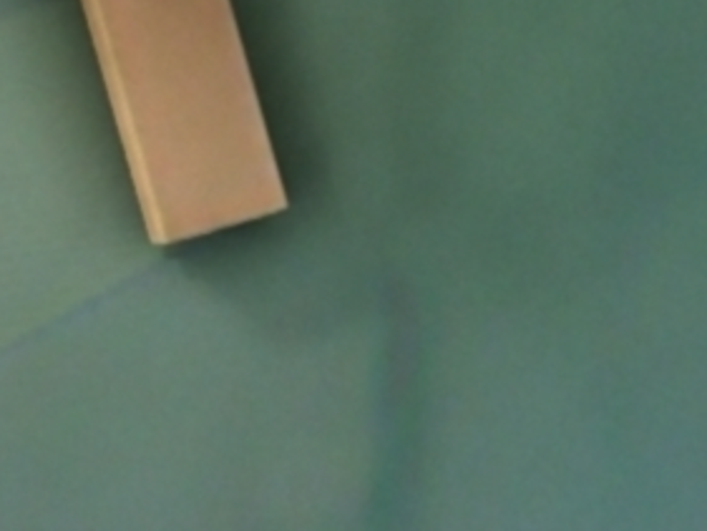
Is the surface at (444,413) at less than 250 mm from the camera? no
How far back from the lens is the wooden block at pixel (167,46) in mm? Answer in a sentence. The wooden block at pixel (167,46) is at a depth of 313 mm.
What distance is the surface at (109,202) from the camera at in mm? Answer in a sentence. The distance from the camera to the surface at (109,202) is 326 mm.
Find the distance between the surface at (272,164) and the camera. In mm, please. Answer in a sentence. The scene depth at the surface at (272,164) is 319 mm.
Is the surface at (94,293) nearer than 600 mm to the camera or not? yes
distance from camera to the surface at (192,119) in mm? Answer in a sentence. From the lens, the surface at (192,119) is about 315 mm away.
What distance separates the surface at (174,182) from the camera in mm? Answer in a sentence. The surface at (174,182) has a depth from the camera of 314 mm.
